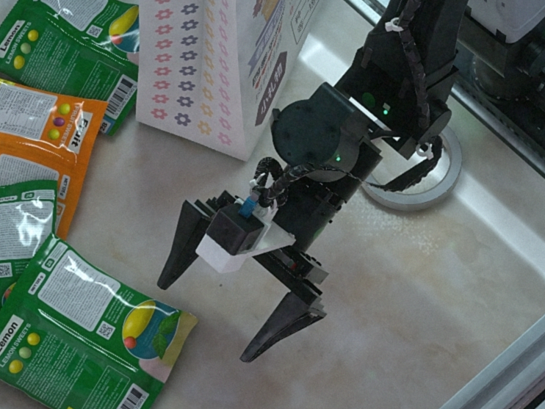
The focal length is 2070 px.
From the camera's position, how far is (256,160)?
6.298 feet

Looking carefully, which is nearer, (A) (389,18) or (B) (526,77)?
(A) (389,18)

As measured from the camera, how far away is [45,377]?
1803 mm

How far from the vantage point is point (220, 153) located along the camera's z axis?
192.4 cm

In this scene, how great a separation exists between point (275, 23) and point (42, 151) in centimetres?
25.0

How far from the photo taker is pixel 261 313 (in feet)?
6.071

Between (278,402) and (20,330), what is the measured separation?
9.24 inches

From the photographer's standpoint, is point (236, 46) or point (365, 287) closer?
point (236, 46)

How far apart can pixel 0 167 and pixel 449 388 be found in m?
0.458

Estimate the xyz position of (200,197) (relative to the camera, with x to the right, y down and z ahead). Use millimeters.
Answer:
(-66, -6, 1905)

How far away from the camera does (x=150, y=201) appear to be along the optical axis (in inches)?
75.02

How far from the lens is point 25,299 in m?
1.825

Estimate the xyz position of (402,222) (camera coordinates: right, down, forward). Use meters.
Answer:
(0.119, 0.016, 1.884)

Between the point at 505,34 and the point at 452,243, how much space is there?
0.695ft

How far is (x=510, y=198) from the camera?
188.9 centimetres

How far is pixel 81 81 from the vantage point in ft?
6.352

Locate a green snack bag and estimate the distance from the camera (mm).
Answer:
[80, 345], 1808 mm
